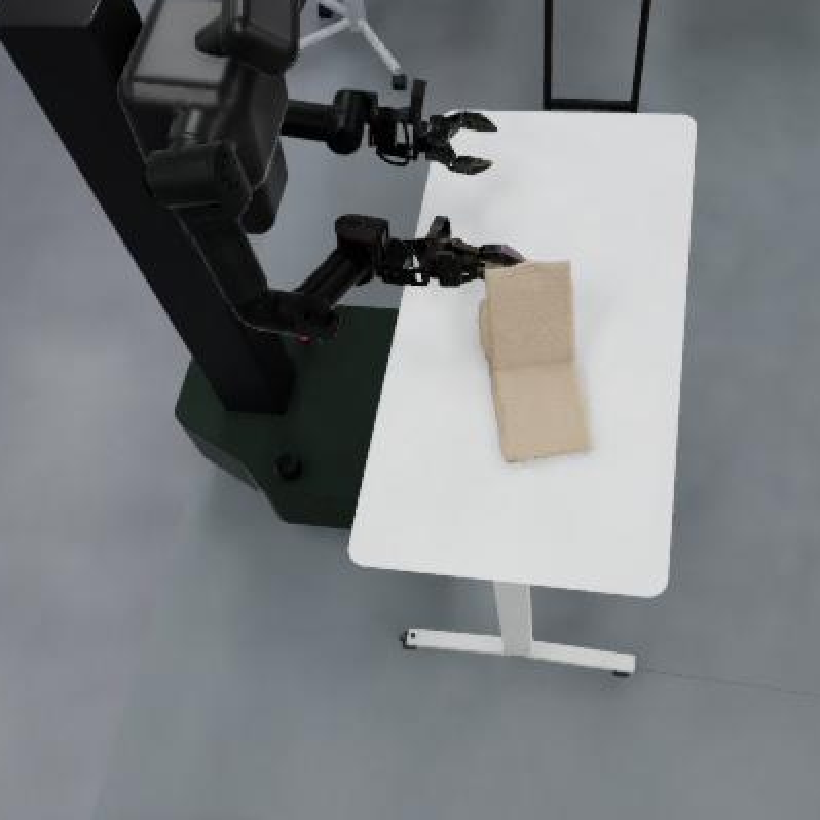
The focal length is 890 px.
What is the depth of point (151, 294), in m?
3.058
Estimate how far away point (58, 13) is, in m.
1.400
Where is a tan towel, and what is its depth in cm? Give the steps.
Pixel: (518, 352)
Endpoints: (520, 263), (544, 457)
Span in the image = sqrt((544 - 520)^2 + (457 - 263)^2) = 195 px
Actual span: about 37.6 cm
Distance = focal length * actual span / span in the image = 890 * 37.6 / 195 = 171.6 cm
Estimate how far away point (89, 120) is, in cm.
155.8
